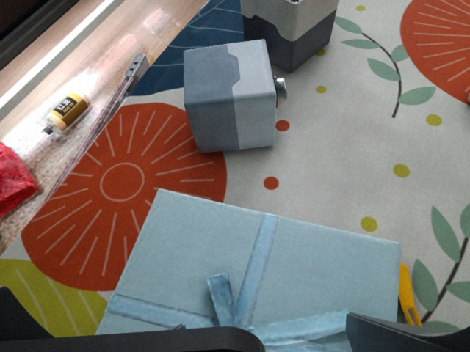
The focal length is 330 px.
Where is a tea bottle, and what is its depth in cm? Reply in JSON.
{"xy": [61, 119], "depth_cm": 128.4}
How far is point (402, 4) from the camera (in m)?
0.402
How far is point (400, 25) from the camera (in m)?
0.383
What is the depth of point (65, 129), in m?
1.326
